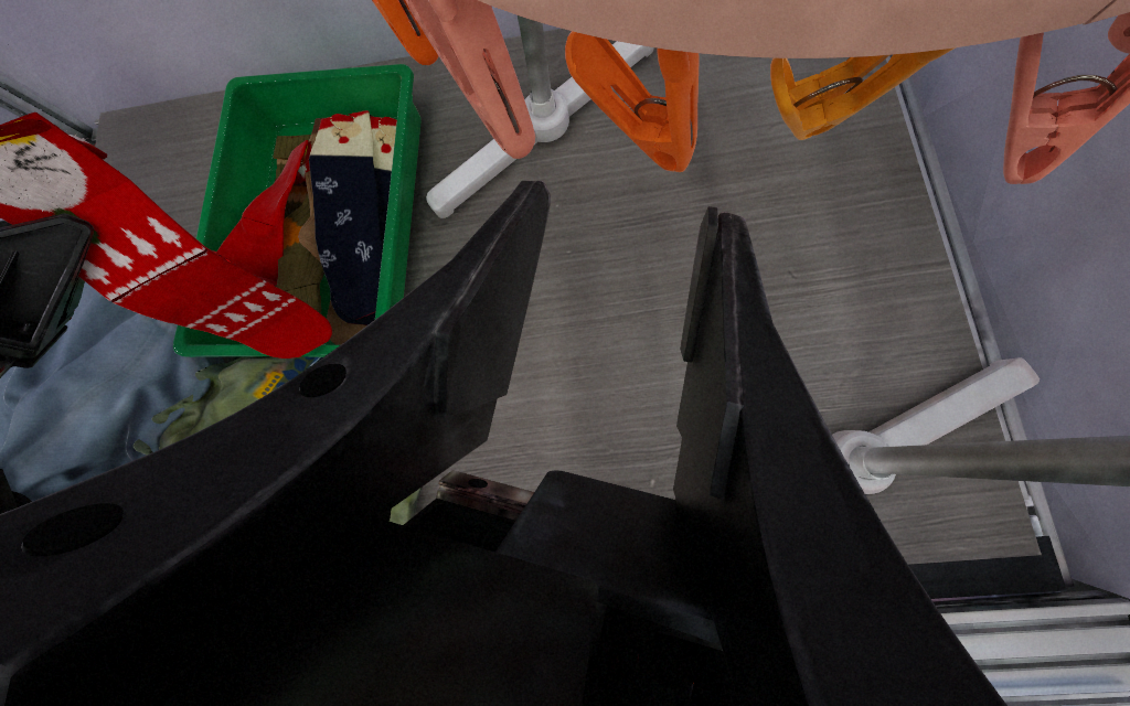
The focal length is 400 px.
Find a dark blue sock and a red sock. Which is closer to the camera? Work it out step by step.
Dark blue sock: pixel (342, 235), depth ≈ 46.2 cm
Red sock: pixel (152, 252), depth ≈ 25.5 cm
Compare the depths: 25.5 < 46.2
Closer to the camera: red sock
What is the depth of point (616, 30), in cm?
8.2
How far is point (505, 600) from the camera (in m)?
0.061
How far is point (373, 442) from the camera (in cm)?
6.2
